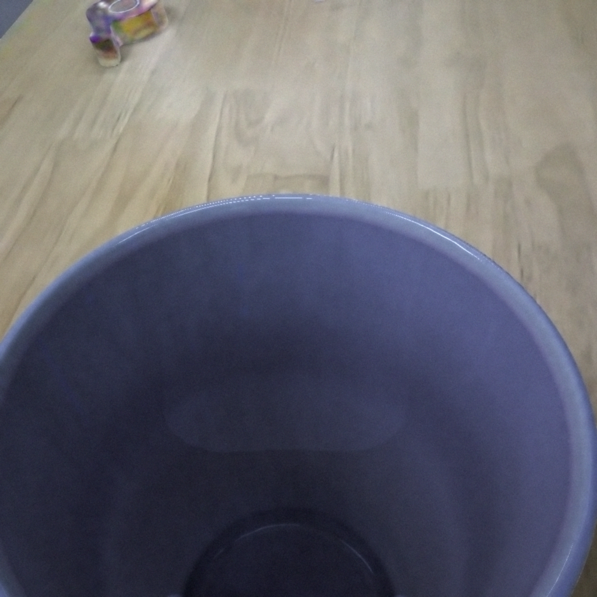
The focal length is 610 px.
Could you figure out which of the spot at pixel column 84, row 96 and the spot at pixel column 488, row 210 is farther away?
the spot at pixel column 84, row 96

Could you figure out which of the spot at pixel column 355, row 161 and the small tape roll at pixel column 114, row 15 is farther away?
the small tape roll at pixel column 114, row 15

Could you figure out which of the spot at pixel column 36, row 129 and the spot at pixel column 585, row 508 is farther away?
the spot at pixel column 36, row 129

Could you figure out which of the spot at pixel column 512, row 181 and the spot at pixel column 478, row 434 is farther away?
the spot at pixel column 512, row 181

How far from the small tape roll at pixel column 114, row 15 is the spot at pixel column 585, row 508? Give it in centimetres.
52.8 cm

